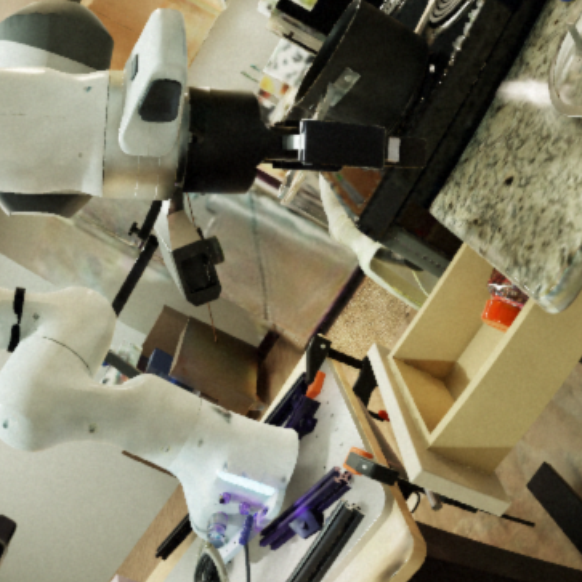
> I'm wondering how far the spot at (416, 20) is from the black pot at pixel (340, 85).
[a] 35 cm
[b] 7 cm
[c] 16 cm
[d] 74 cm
a
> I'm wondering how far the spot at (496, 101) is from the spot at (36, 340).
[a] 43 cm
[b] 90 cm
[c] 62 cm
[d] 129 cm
c
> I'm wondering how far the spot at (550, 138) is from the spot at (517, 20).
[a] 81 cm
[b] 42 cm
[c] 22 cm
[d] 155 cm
c
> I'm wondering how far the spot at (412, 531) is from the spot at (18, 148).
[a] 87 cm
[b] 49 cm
b
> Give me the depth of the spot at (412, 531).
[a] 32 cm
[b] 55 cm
b
